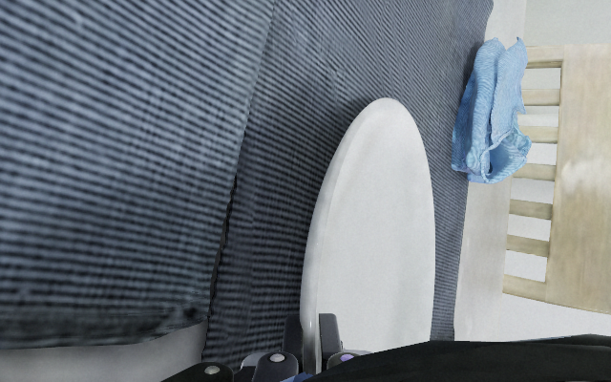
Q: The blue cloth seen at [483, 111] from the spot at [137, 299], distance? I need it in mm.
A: 325 mm.
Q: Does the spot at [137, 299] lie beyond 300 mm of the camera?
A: No.
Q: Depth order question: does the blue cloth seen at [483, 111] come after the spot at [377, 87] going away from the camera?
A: Yes.
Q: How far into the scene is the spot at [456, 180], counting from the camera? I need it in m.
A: 0.434 m.
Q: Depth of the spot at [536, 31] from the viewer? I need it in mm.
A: 1826 mm.
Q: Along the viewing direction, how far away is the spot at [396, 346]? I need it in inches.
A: 11.8 in.
